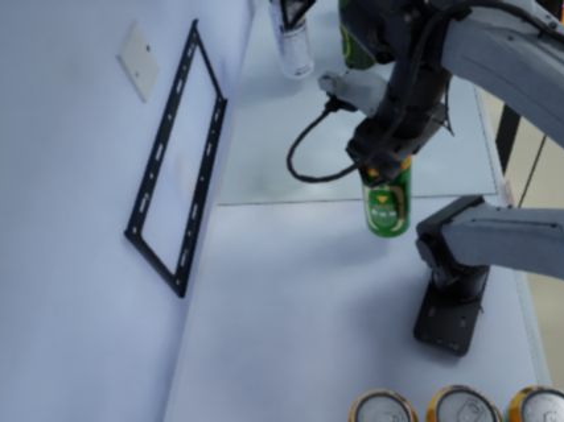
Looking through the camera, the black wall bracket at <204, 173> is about 0.905 meters away.
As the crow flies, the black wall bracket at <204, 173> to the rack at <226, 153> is 0.066 meters.
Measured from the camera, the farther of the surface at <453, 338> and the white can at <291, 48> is the white can at <291, 48>.
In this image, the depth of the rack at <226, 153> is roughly 0.935 meters.
